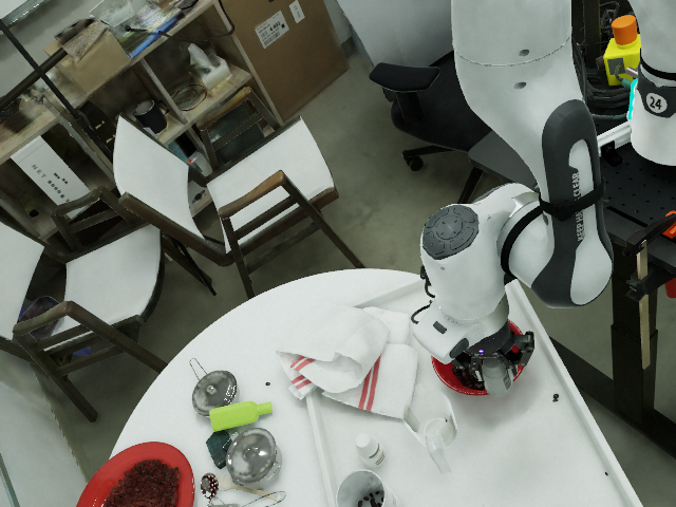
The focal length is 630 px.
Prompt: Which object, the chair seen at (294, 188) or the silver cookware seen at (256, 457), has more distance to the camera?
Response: chair

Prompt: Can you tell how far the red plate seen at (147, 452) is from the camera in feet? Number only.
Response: 4.1

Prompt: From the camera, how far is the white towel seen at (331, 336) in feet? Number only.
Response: 4.0

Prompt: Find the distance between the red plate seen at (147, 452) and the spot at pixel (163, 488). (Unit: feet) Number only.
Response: 0.3

